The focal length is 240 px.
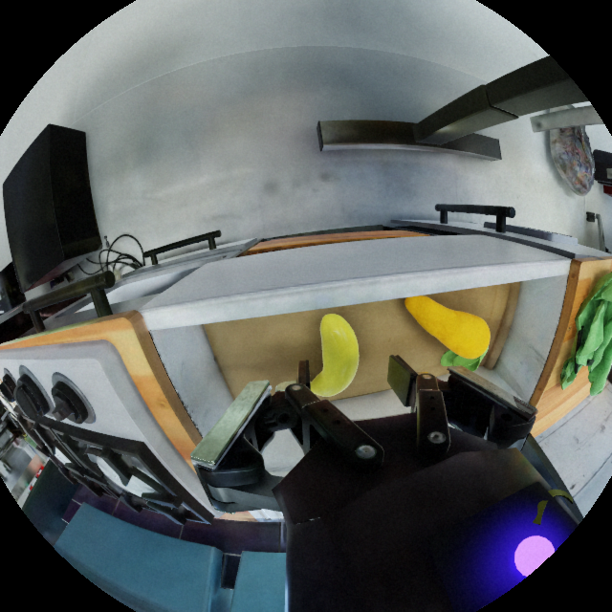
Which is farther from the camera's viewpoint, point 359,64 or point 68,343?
point 359,64

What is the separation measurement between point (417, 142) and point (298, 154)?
0.329 m

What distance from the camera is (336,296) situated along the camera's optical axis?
11.9 centimetres

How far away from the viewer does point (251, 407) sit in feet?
0.302

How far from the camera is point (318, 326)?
0.203 m

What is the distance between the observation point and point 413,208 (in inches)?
24.46

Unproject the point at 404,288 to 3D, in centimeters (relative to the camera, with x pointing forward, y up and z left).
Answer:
(11.9, 0.9, -5.2)

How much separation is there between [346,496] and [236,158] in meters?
0.708

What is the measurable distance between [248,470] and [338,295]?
88 mm

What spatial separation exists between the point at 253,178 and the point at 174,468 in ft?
2.121

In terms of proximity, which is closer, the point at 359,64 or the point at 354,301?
the point at 354,301

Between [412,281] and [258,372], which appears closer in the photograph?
[412,281]

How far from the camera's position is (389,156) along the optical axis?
0.564 m

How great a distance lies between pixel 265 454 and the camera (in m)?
0.199

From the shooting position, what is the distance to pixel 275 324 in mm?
199

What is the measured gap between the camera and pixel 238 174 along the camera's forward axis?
1.878ft

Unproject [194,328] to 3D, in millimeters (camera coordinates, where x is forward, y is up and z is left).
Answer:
(182, -18, 91)
